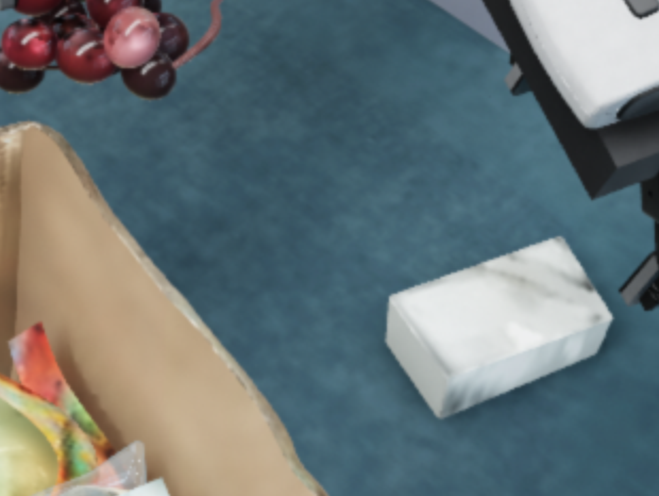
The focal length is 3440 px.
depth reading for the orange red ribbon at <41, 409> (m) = 1.28
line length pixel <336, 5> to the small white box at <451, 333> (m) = 0.22
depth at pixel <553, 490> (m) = 1.39
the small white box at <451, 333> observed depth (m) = 1.40
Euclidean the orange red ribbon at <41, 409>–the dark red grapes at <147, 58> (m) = 0.16
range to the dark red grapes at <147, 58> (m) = 1.18
